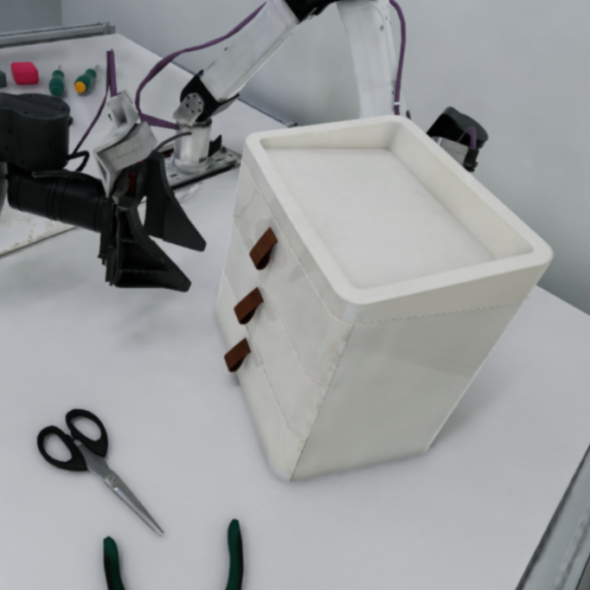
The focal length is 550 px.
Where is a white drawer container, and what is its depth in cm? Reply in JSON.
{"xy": [345, 300], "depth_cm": 41.2}
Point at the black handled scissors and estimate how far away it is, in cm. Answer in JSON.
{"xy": [92, 457], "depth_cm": 55.0}
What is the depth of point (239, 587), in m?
0.47
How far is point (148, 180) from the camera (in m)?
0.62
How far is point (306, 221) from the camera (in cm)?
48.1
